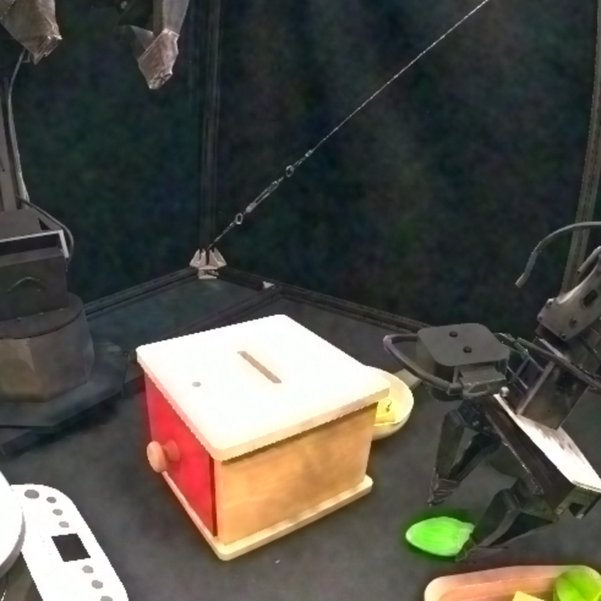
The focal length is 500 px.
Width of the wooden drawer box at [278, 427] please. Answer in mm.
I'd say 174 mm.
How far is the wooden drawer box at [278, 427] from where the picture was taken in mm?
Roughly 309 mm.
